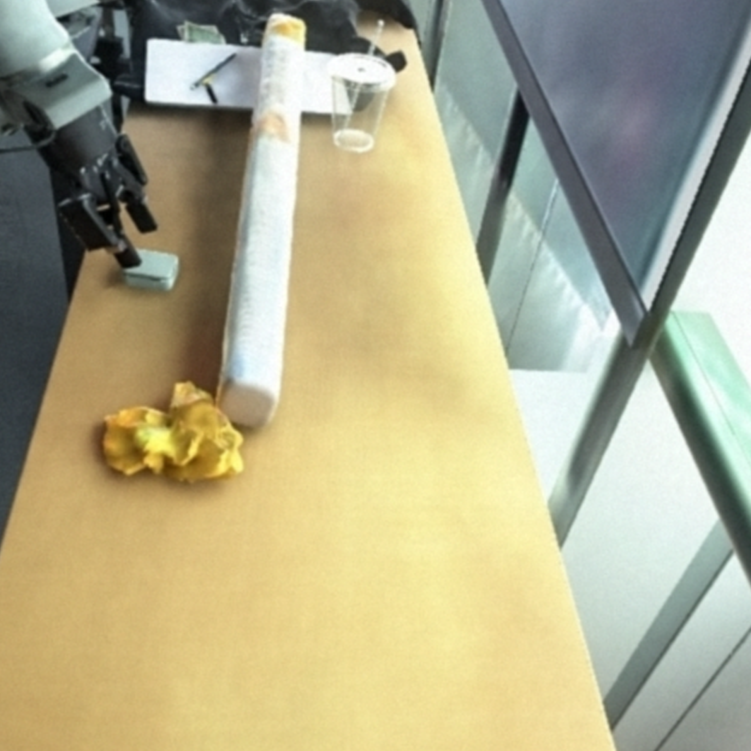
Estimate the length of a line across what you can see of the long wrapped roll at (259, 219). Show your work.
Physical span ≈ 5.8 cm
Opposite edges: (239, 217), (292, 223)
Span in the image = √((292 - 239)² + (223 - 217)²) = 53 px
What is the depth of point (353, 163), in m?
1.196
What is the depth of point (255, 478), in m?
0.758
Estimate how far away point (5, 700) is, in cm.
58.4
